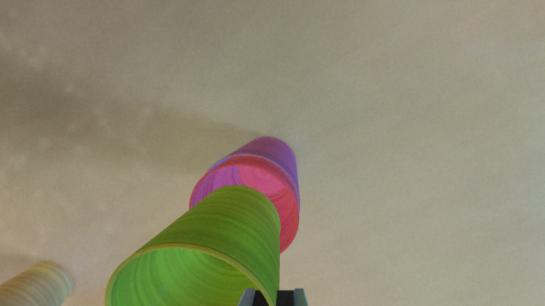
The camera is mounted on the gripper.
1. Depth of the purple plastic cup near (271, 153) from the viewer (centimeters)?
24.5 centimeters.
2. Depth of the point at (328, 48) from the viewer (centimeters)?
27.4 centimeters.
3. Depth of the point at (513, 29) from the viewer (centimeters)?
24.4 centimeters.
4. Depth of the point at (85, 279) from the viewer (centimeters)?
41.3 centimeters.
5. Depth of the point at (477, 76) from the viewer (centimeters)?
26.1 centimeters.
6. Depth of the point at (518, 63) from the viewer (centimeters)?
25.2 centimeters.
